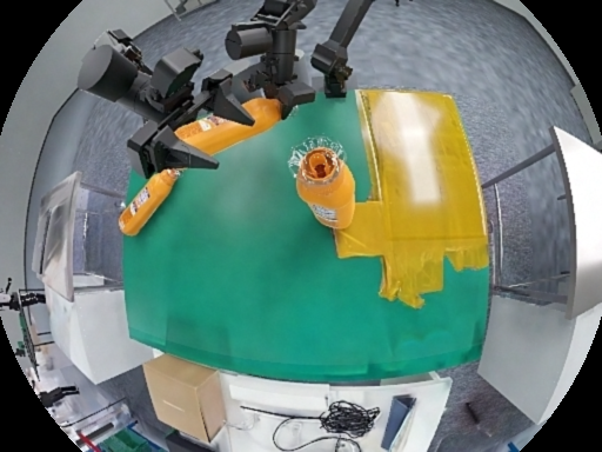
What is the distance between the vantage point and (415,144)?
19.16 inches

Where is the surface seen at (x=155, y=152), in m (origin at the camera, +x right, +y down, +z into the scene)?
(-0.151, -0.077, 0.181)

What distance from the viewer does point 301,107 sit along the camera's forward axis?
0.558 meters

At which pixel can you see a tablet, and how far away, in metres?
(390, 440), 0.376 metres

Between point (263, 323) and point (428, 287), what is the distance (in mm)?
414

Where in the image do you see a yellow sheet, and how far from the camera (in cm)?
[433, 210], 46.0 cm

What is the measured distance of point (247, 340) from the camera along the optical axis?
501 millimetres

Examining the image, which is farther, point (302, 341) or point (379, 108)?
point (379, 108)

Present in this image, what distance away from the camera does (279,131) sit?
0.559 m

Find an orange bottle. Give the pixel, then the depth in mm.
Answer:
[142,213], 550 mm

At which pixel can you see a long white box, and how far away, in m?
[313, 400], 0.406 m

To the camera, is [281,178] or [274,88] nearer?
[274,88]

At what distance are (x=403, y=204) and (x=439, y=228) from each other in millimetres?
110

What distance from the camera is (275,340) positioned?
0.490 metres

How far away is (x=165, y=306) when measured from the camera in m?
0.557

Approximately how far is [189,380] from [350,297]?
0.487 meters

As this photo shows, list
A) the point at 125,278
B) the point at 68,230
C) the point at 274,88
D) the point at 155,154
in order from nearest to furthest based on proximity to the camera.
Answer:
the point at 155,154 → the point at 274,88 → the point at 125,278 → the point at 68,230

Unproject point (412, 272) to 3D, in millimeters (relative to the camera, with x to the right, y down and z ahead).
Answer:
(261, 109, 456)

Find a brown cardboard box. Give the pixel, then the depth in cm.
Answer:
(172, 394), 40.2 cm

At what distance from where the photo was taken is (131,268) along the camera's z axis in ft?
1.973

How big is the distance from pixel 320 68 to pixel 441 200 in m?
0.441

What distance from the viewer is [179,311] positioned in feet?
1.791
